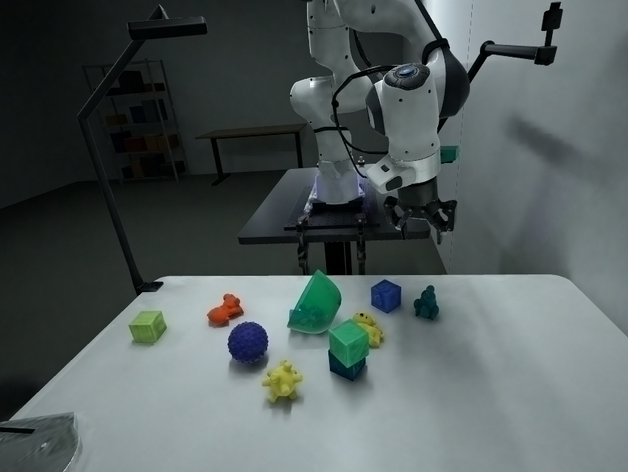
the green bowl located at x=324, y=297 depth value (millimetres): 717
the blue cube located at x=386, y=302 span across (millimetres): 75
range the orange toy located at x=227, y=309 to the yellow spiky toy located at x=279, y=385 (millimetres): 309
